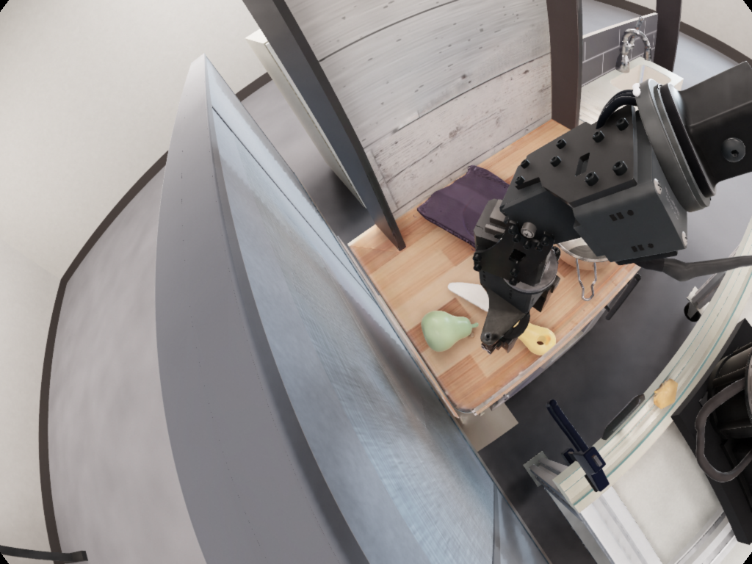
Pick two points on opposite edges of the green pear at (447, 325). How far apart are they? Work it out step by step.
True size ≈ 3.5 cm
Opposite edges: (437, 310), (457, 340)
Size in pixels = √((457 - 437)² + (340 - 310)²) = 36 px
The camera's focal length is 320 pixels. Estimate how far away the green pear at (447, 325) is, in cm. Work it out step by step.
Depth = focal length × true size / size in pixels = 320 × 3.5 / 36 = 31.1 cm
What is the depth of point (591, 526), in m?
0.183
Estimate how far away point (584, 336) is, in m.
0.709
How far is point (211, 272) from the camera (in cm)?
14.3
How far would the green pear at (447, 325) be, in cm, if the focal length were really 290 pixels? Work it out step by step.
Depth = focal length × true size / size in pixels = 290 × 3.5 / 36 = 28.2 cm
